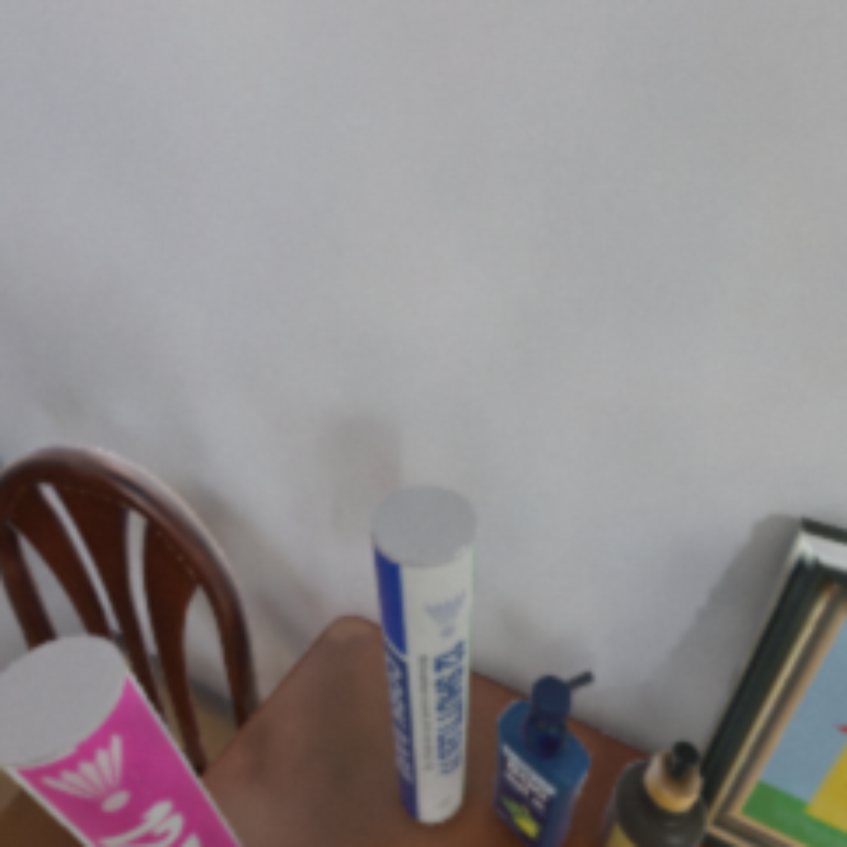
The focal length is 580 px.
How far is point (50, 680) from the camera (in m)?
0.30
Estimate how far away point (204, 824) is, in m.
0.40
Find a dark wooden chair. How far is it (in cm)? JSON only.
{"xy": [106, 477], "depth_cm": 69.1}
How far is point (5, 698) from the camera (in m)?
0.30
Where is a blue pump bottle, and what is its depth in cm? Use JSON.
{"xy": [530, 806], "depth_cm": 51.7}
